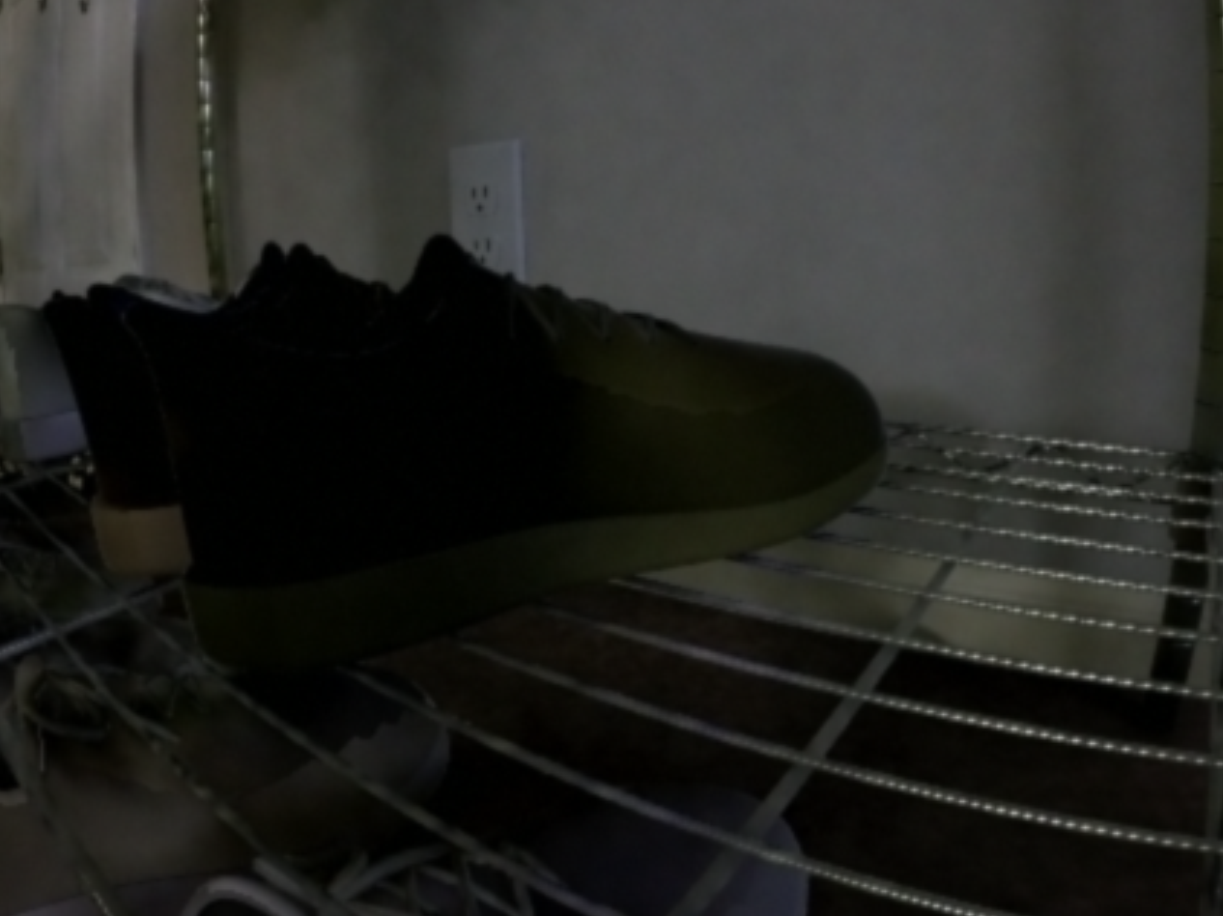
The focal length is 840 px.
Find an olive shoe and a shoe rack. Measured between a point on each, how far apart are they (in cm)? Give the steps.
Olive shoe: at (508, 384), depth ~ 24.2 cm
Shoe rack: at (1172, 659), depth ~ 37.9 cm
Difference across the image ~ 32.2 cm
Depth difference = 37.9 - 24.2 = 13.7 cm
Total distance = sqrt(difference across the image**2 + depth difference**2) = sqrt(32.2**2 + 13.7**2) = 35.0 cm
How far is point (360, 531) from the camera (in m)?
0.205
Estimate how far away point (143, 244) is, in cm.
90.0
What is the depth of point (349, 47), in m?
0.644
